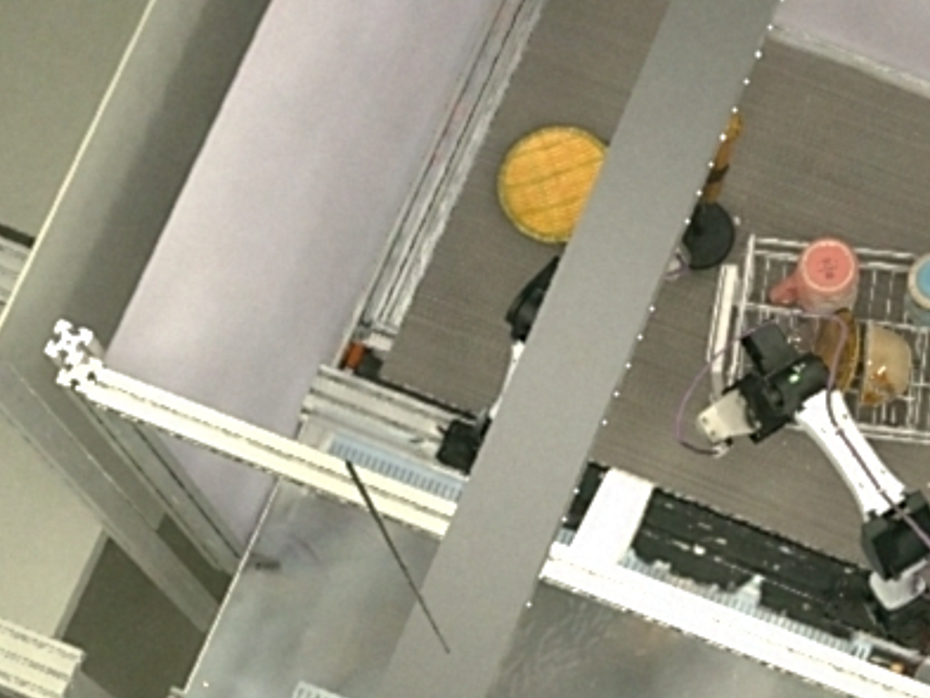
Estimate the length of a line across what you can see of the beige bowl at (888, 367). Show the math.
Physical span: about 10.3 cm
Edge pixels: (881, 404), (891, 331)
Span in pixels = sqrt((891 - 881)^2 + (404 - 331)^2) = 74 px
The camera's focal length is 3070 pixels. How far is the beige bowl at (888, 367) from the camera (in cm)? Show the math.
Distance from the camera = focal length * physical span / span in pixels = 3070 * 10.3 / 74 = 427.3 cm
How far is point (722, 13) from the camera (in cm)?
262.1
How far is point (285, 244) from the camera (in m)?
4.07
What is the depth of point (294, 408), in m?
4.44
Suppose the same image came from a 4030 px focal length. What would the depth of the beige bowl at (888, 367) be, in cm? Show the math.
Distance from the camera = focal length * physical span / span in pixels = 4030 * 10.3 / 74 = 560.9 cm
